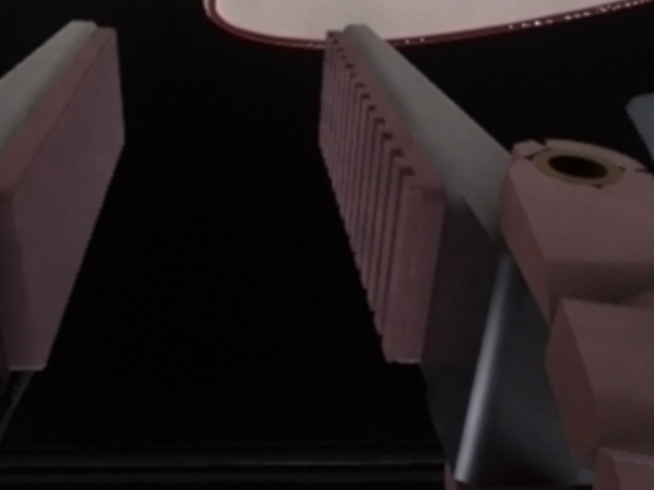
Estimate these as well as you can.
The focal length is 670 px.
Measured from the camera, pixel <45, 322> is 6 centimeters away.
The distance from the camera to pixel <108, 13> is 122 centimeters.
Depth comparison of pixel <218, 453> and pixel <133, 259>: the farther is pixel <133, 259>.
From the viewpoint of this photo, pixel <93, 400> is 120 centimeters away.
The distance from pixel <259, 233> to pixel <45, 322> is 108 centimeters.
